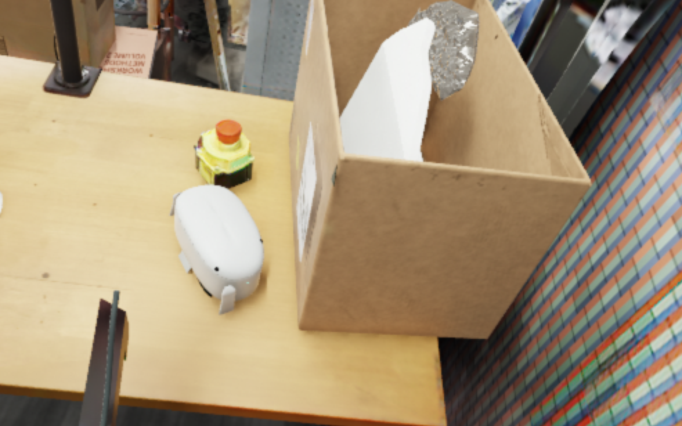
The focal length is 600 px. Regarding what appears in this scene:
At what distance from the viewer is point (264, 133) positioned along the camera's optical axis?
1037 mm

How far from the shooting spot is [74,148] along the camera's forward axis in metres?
0.928

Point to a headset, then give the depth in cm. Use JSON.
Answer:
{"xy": [227, 251], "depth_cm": 76.1}

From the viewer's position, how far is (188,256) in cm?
79.6

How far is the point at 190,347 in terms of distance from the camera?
74.5cm

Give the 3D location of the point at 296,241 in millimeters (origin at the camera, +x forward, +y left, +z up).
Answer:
(853, 63, -41)

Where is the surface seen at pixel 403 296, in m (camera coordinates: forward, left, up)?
(0.747, -0.078, -0.105)

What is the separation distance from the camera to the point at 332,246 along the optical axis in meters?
0.666

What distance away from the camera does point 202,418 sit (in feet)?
5.133

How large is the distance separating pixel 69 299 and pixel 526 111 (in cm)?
62.2

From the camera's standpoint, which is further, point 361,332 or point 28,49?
point 28,49

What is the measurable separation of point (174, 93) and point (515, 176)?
682 mm

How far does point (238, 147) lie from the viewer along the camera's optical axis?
0.896 metres

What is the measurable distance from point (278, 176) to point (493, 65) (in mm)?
375

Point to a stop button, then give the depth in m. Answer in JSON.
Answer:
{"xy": [223, 159], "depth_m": 0.875}

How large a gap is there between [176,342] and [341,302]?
21.3 cm

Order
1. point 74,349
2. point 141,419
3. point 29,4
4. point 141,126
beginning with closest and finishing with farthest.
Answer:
point 74,349 < point 141,126 < point 29,4 < point 141,419

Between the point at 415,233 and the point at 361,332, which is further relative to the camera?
the point at 361,332

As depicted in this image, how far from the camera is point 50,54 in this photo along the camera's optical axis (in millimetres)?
1474
